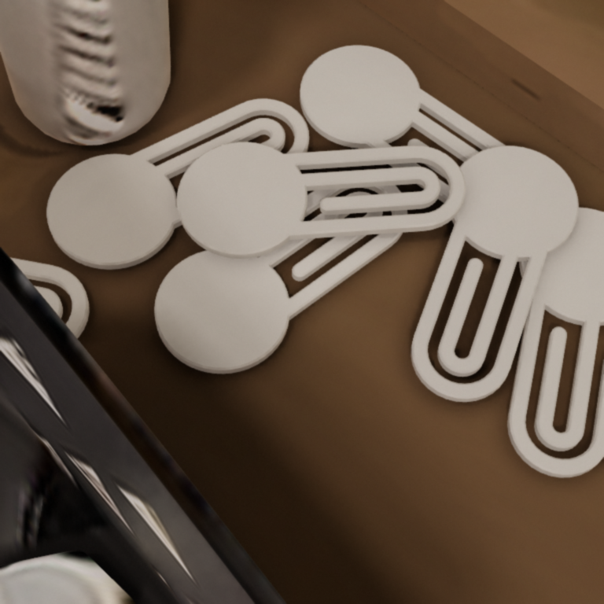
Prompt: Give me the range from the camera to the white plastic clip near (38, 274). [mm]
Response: 246

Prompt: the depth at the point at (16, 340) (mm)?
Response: 172

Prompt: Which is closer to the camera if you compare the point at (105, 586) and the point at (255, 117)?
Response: point at (105, 586)

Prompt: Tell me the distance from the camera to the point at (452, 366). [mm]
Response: 238

